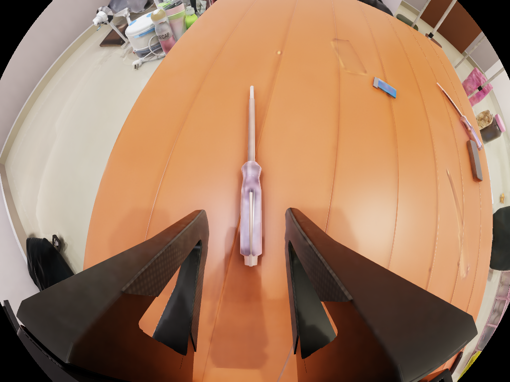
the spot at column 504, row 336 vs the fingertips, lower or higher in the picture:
lower
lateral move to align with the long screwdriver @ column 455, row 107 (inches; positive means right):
11
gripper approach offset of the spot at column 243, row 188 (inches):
1
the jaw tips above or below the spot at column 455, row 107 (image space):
below
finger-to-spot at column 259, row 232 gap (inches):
1
